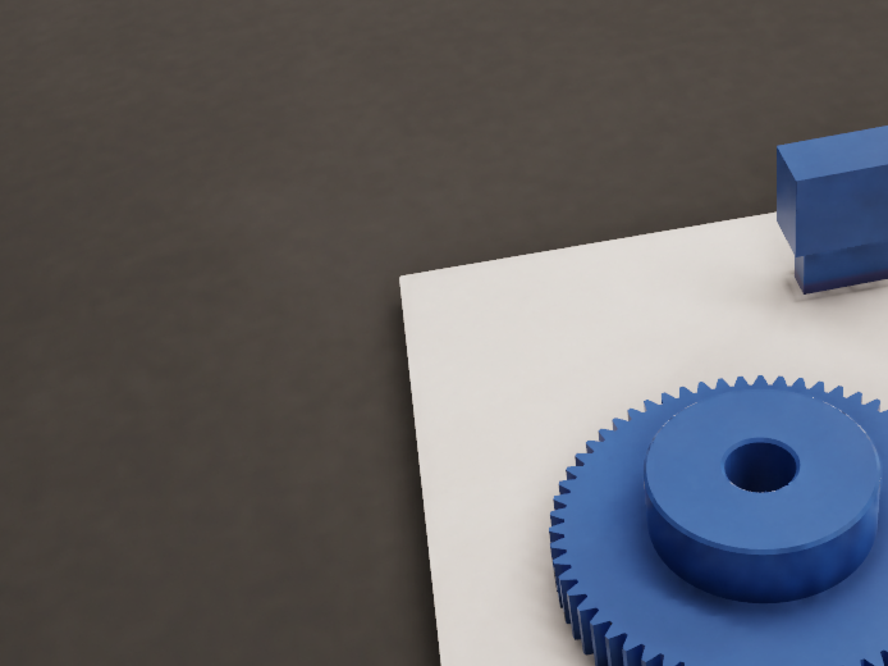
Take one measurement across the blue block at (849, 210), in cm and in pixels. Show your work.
Actual size ≈ 2.8 cm
Edge pixels: (835, 134), (862, 282)
Size in the image = sqrt((862 - 835)^2 + (282 - 134)^2) = 150 px
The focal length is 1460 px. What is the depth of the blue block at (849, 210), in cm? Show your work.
Depth = focal length * actual size / size in the image = 1460 * 2.8 / 150 = 27.3 cm
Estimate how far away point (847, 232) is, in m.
0.26
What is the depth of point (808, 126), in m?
0.32
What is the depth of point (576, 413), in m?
0.25
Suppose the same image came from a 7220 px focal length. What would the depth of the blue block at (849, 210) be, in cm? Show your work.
Depth = focal length * actual size / size in the image = 7220 * 2.8 / 150 = 134.8 cm
